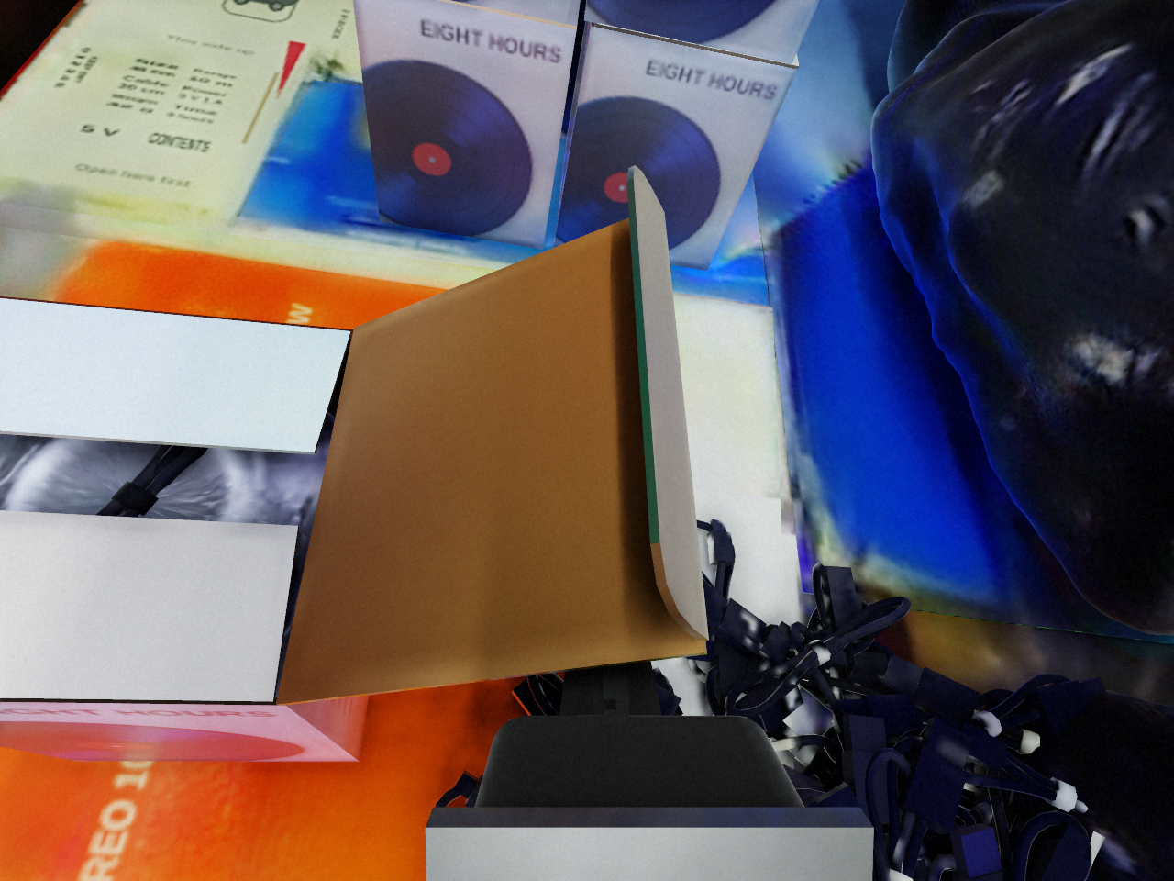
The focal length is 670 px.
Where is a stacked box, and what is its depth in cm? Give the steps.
Pixel: (448, 150)
Edge pixels: (368, 124), (562, 124)
Apparent size = 562 - 368 = 194 px
True size: about 9.2 cm
Depth = focal length * true size / apparent size = 670 * 9.2 / 194 = 31.8 cm
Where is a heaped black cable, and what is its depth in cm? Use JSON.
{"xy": [767, 708], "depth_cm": 23.4}
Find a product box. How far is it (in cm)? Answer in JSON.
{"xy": [563, 459], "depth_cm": 12.6}
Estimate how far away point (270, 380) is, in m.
0.168
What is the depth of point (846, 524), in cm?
32.0
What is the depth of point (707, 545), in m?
0.302
